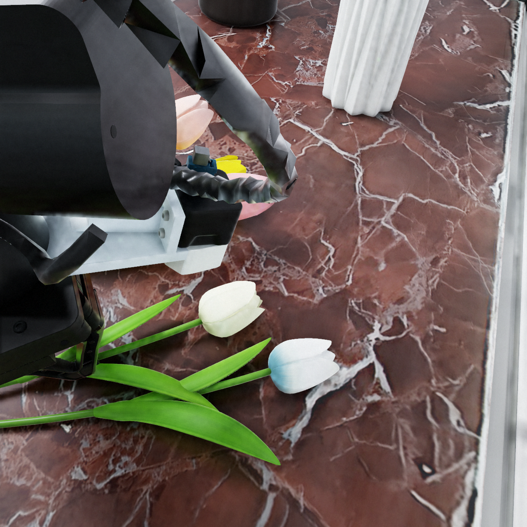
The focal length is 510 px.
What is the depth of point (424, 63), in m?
0.60
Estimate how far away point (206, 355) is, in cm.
34.2
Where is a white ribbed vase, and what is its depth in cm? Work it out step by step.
Position in the image: (364, 52)
Edge pixels: (331, 45), (408, 61)
Span in pixels = √((408 − 331)² + (61 − 45)²) = 79 px
Physical span ≈ 7.5 cm
Depth = focal length × physical span ÷ span in pixels = 510 × 7.5 ÷ 79 = 48.4 cm
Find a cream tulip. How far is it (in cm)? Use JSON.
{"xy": [226, 300], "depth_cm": 33.4}
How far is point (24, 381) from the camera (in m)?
0.31
